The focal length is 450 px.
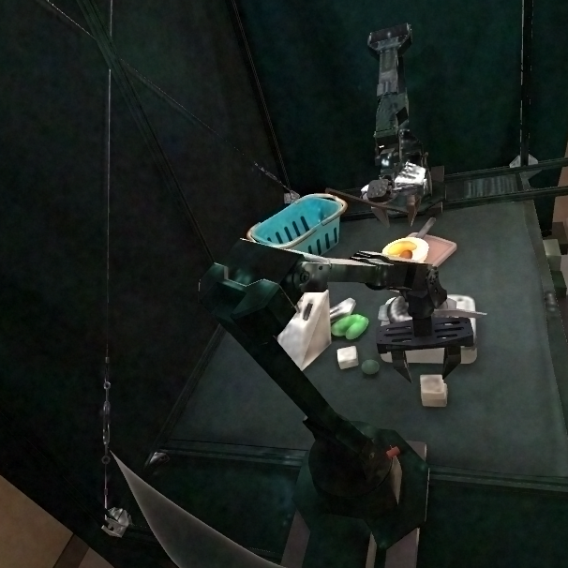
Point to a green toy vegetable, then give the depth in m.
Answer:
(351, 330), 0.978 m

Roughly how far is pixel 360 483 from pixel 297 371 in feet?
0.772

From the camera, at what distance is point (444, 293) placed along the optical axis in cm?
67.2

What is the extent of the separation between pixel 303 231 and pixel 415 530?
0.972 m

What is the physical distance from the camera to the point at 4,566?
52.70 inches

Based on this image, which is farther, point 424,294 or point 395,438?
point 395,438

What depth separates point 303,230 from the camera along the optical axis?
1.423 m

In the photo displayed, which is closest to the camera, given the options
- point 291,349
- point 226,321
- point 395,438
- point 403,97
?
point 226,321

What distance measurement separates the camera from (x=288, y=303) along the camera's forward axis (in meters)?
0.400

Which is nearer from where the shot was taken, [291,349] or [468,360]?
[468,360]

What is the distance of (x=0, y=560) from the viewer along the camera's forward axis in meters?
1.330

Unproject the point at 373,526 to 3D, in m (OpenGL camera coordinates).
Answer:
(0.128, -0.347, -0.620)

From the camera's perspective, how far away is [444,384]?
2.609 feet

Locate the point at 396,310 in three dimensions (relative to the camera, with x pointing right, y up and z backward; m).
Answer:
(0.223, -0.054, -0.889)

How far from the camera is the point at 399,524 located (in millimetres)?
611

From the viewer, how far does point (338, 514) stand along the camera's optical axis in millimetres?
627

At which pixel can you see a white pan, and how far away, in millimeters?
[422, 252], 1148 millimeters

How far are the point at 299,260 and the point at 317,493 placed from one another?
45.0 cm

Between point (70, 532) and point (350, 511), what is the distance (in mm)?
1402
